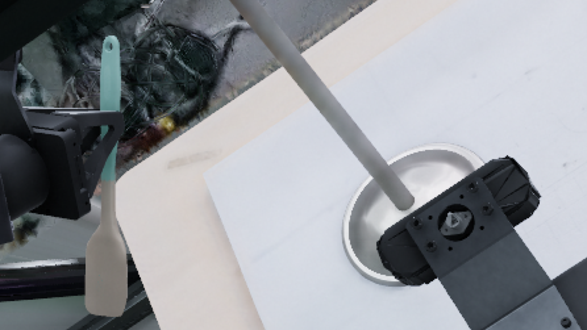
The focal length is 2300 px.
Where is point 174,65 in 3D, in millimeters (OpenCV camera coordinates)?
(-171, -143, 3288)

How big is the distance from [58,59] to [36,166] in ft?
5.99

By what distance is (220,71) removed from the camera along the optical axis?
10.609ft

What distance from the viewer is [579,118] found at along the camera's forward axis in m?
2.02

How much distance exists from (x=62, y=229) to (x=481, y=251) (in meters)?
1.98

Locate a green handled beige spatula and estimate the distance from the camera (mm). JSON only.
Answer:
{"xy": [100, 296], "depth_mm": 1729}

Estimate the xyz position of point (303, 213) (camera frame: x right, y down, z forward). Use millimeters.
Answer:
(9, 45, 2118)

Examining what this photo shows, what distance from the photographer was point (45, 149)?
5.270 ft

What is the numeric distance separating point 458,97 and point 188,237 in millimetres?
299

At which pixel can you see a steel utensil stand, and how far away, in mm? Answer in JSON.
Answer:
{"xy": [365, 222], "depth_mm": 2052}

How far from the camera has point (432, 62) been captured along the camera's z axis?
2.15 m

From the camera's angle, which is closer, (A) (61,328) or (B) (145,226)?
(B) (145,226)

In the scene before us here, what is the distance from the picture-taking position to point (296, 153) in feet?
7.11

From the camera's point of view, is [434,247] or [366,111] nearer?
[434,247]

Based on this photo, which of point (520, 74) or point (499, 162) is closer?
point (499, 162)

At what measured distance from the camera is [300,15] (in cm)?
322.3

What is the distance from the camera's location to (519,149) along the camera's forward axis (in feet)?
6.67

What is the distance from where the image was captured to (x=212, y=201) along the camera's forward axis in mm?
2212

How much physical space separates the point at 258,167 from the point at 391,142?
0.14 meters
